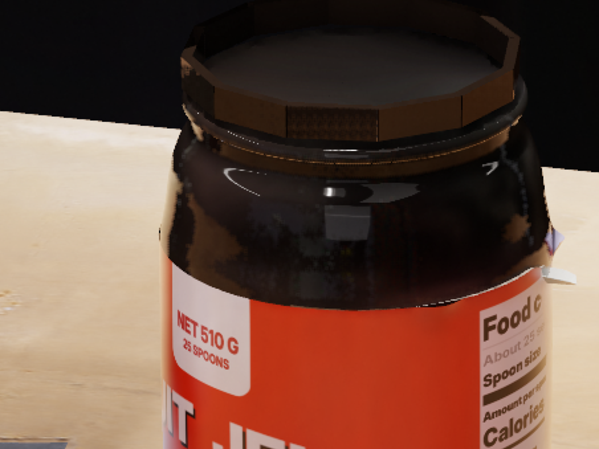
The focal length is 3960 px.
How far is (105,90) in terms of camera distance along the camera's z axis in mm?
1263

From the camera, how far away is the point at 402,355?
0.687 meters

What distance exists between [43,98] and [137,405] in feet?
1.345

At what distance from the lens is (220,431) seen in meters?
0.702

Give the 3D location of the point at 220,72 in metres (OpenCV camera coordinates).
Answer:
(-0.014, -0.027, 0.712)

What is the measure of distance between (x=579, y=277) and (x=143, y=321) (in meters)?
0.104

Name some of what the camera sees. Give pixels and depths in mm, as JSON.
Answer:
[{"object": "jar", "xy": [373, 448], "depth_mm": 693}]

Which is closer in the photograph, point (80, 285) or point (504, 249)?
point (504, 249)

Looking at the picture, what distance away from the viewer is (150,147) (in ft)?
3.291

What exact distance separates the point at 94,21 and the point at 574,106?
16.6cm

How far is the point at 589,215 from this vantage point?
96.1cm

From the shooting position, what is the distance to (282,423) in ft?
2.277

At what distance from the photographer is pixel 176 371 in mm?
710

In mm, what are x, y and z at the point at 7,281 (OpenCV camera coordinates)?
(-68, 13, 928)

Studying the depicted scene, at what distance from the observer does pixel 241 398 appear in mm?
696

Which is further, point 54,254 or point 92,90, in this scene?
point 92,90

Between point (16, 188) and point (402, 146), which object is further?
point (16, 188)
